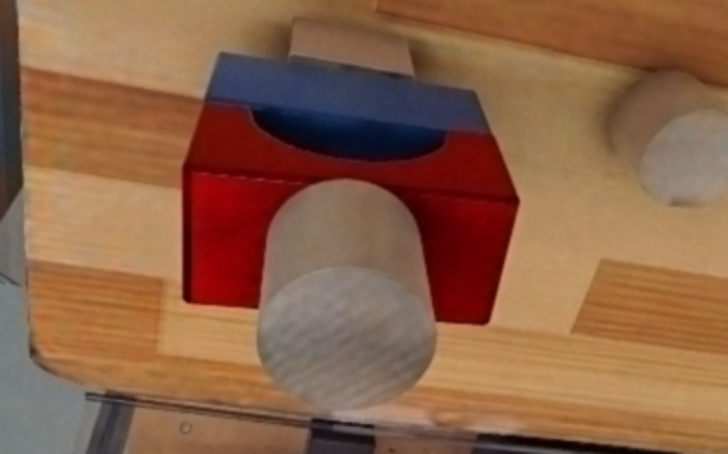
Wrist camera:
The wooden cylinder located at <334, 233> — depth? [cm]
approx. 13.3 cm
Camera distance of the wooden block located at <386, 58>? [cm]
approx. 20.9 cm
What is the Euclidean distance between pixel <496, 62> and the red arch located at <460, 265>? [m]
approx. 0.090 m
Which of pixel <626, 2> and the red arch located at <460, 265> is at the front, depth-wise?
the red arch located at <460, 265>
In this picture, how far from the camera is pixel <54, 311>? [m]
approx. 0.267 m
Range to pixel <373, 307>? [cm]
approx. 12.8 cm
